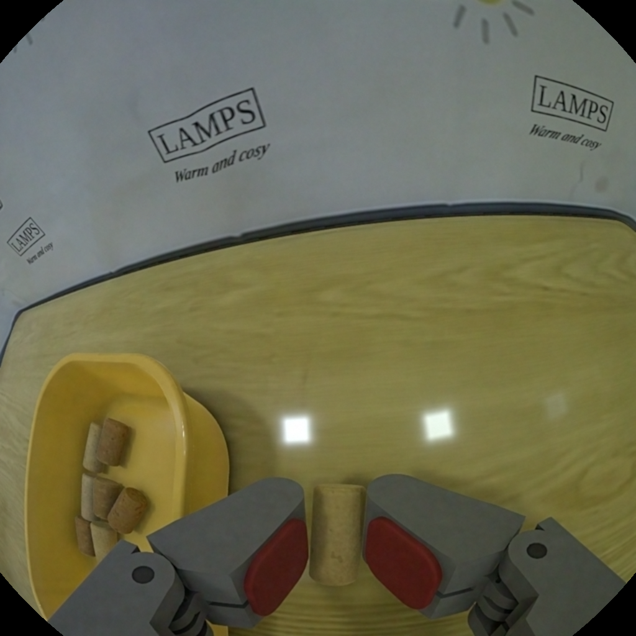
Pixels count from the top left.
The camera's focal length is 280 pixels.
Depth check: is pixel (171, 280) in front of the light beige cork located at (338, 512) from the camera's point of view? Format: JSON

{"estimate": false}

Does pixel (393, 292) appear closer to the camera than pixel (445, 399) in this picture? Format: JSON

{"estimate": false}

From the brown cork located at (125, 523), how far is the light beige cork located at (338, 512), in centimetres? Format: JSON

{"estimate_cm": 16.2}

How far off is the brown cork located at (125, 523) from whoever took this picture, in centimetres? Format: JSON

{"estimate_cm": 12.3}

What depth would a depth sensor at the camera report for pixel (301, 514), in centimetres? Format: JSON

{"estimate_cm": 7.3}

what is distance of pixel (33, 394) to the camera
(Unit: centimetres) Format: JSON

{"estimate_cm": 22.5}

